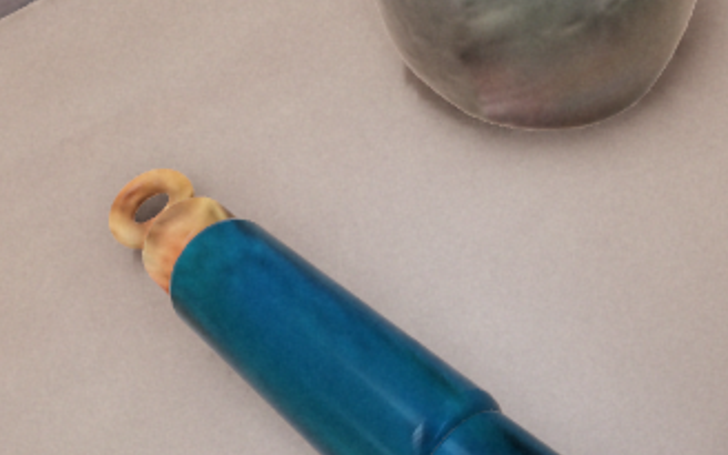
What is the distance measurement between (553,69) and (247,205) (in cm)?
9.2

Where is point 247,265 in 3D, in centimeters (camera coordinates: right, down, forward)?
(-2.7, 0.8, 19.5)

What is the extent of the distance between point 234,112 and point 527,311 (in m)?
0.11

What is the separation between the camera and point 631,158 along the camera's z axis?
22.1 cm

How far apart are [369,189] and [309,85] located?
0.155 feet

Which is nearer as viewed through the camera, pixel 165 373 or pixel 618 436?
pixel 618 436

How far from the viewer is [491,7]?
0.19 metres

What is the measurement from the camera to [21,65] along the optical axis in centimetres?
31.2

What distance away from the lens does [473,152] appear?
0.769 ft

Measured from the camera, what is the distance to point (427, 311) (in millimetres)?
212

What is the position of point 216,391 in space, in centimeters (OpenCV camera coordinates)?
(-3.7, 4.0, 21.6)

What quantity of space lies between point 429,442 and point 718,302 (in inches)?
3.06

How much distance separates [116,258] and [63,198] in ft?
0.12

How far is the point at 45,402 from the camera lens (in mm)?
227

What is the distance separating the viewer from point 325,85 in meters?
0.26

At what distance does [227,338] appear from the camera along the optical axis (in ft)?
0.62

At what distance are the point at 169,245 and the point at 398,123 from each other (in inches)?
2.99

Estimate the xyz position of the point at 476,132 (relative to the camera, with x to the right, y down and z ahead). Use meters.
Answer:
(0.030, -0.026, 0.238)

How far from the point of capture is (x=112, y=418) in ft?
0.72
